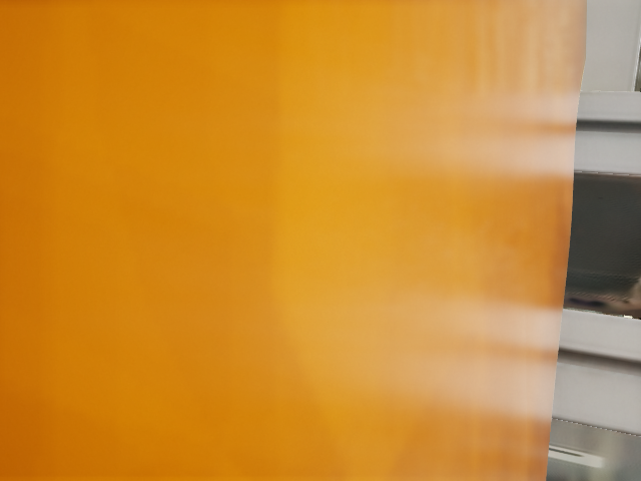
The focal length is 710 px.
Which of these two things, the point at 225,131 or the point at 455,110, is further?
the point at 455,110

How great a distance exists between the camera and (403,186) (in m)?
0.070

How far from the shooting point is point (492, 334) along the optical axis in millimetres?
127

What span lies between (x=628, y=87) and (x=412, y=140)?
0.549 m

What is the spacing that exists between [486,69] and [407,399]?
52mm

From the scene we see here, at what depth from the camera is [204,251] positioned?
3.8 centimetres

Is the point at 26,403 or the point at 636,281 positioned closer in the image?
the point at 26,403

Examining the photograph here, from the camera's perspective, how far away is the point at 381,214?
6.5 centimetres

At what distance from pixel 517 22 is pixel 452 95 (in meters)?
0.051

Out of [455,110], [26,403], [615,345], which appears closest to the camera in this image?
[26,403]

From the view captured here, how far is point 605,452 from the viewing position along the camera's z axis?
340 mm

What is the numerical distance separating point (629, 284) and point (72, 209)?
1.584 ft

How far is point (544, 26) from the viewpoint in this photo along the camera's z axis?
16.7cm

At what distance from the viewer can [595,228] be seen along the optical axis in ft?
1.355

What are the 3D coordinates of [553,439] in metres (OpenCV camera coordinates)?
(0.114, 0.097, 0.347)

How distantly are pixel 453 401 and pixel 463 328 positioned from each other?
0.011 meters

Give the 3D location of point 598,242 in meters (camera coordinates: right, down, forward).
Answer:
(0.167, 0.001, 0.425)

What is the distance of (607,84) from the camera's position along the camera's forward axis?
0.564 m

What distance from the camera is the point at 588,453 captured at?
0.352m

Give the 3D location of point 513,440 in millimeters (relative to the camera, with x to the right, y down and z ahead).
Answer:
(44, 46, 162)

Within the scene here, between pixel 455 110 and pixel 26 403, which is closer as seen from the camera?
pixel 26 403

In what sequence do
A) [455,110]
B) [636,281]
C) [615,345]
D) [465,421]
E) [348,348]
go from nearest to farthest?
1. [348,348]
2. [455,110]
3. [465,421]
4. [615,345]
5. [636,281]

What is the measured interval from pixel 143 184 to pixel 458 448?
86 mm
